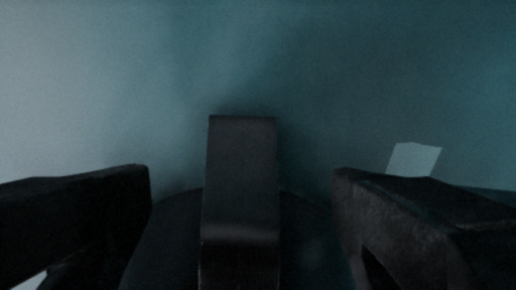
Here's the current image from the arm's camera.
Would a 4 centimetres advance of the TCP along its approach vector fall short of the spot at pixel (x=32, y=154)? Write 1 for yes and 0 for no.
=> 0
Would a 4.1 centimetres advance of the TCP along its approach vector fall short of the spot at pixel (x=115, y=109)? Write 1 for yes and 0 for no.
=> 0
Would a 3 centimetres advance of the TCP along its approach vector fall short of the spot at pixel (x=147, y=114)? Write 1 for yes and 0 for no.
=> 0
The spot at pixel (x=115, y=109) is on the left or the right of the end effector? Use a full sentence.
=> Relative to the gripper, the spot at pixel (x=115, y=109) is on the left.
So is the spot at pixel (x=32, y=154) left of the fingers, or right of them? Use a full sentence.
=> Relative to the gripper, the spot at pixel (x=32, y=154) is on the left.
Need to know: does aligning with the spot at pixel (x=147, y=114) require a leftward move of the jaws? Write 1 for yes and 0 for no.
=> 1
